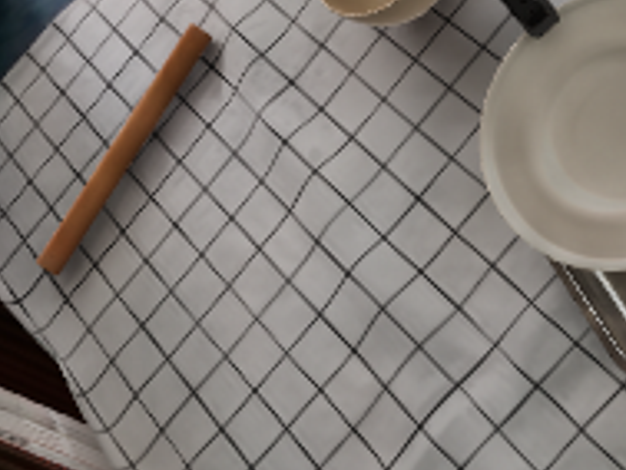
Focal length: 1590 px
**Question:** depth check: the spot at pixel (515, 107) beyond the spot at pixel (260, 233)? Answer in JSON.
**Answer:** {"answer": false}

**Question:** what depth is the brown wooden stick at (140, 127) at
Give it in m. Answer in JSON.
**Answer:** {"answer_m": 1.38}

**Question:** Identify the one closer to the camera: the spot at pixel (491, 28) or the spot at pixel (203, 81). Answer in JSON.
**Answer:** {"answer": "spot at pixel (491, 28)"}

**Question:** Measure the brown wooden stick at (140, 127) to the spot at pixel (491, 28), straight line. Give it in m. Answer in JSON.
**Answer:** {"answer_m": 0.34}

**Question:** depth from camera for the spot at pixel (154, 230)
Give it in m. Answer in JSON.
**Answer:** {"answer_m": 1.34}

